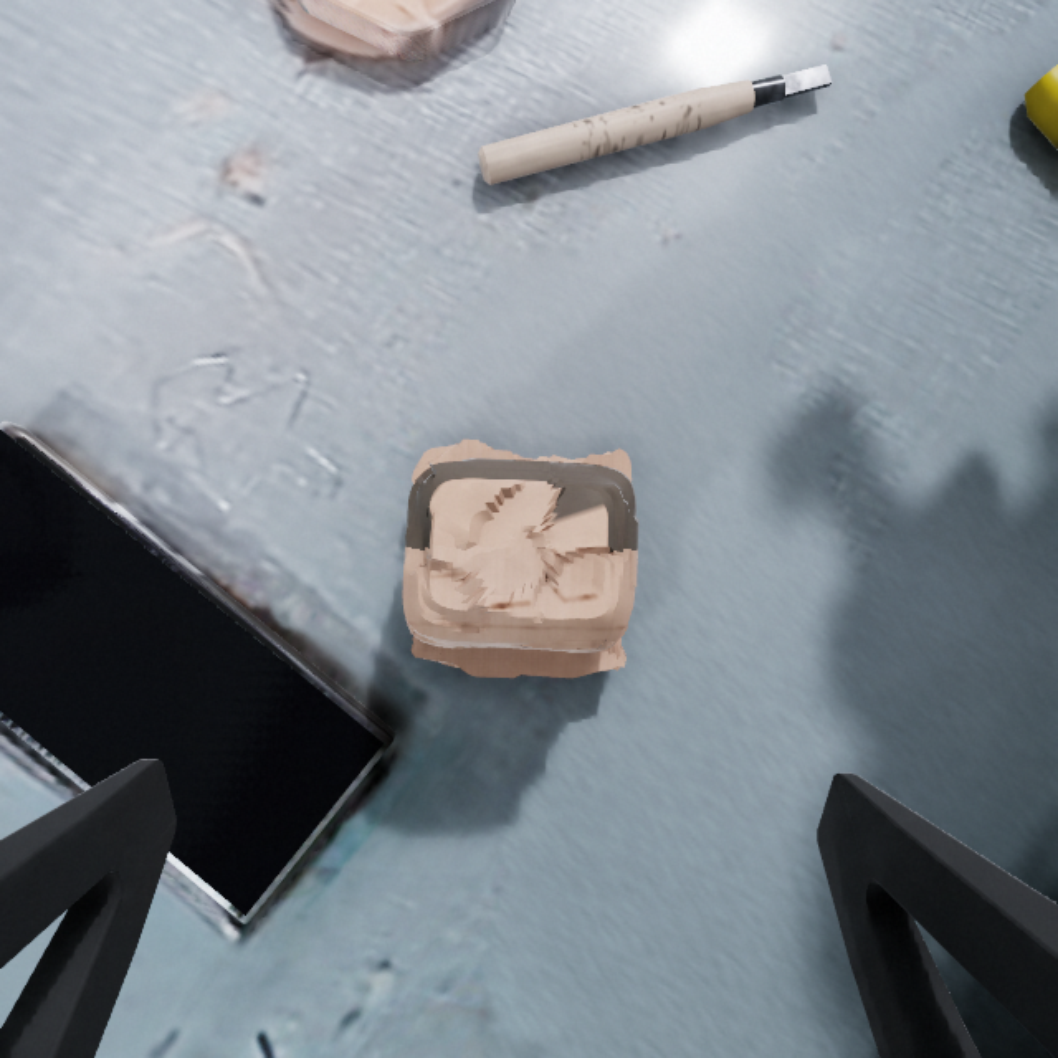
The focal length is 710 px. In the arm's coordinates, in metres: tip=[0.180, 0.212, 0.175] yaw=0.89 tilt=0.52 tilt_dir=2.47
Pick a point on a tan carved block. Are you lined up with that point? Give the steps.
Tan carved block: at (538, 584)
Going straight down, the gripper lands at: (507, 679)
Error right in the picture ≈ 0.006 m
Error up in the picture ≈ 0.033 m
Picture right, in the arm's axes = (cos(yaw), sin(yaw)) = (cos(0.89), sin(0.89)) = (0.629, 0.777)
Picture up, in the arm's axes = (-sin(yaw), cos(yaw)) = (-0.777, 0.629)
Move = error right × picture right + error up × picture up = 0.006 × (0.629, 0.777) + 0.033 × (-0.777, 0.629) = (-0.022, 0.025) m
New position = tip + move = (0.180, 0.212) + (-0.022, 0.025) = (0.158, 0.237) m
Distance to move = √((-0.022)² + 0.025²) = 0.033 m
Lined up (within 0.02 m)? 0.033 ≥ 0.02, so no
